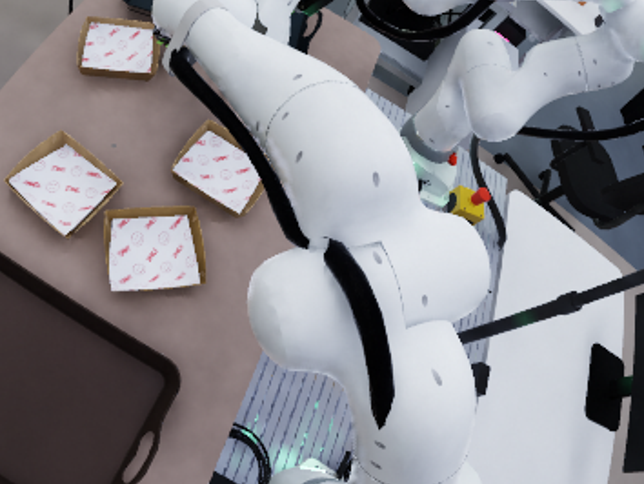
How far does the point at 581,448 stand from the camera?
123.3 centimetres

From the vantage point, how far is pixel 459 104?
3.358 feet

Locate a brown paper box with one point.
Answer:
(115,20)

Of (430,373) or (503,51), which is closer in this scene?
(430,373)

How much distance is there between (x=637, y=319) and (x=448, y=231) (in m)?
1.254

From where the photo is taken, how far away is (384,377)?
0.364 metres

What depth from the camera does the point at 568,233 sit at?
4.940 ft

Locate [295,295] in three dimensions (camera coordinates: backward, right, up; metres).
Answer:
(-0.384, -0.020, -0.040)

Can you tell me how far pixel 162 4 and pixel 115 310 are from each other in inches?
16.97

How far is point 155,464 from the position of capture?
64.7cm

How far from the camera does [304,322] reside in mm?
381

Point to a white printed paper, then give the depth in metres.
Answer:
[159, 264], 0.753 metres

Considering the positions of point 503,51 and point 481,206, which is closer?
point 503,51

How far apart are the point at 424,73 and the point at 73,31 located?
1.927 metres

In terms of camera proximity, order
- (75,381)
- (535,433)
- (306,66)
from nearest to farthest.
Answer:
1. (306,66)
2. (75,381)
3. (535,433)

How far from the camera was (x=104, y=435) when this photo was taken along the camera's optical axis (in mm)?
627

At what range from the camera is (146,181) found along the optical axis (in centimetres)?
79.5

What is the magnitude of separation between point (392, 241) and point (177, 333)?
44.0 centimetres

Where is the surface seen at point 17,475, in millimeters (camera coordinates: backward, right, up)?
(-551, -406, -313)
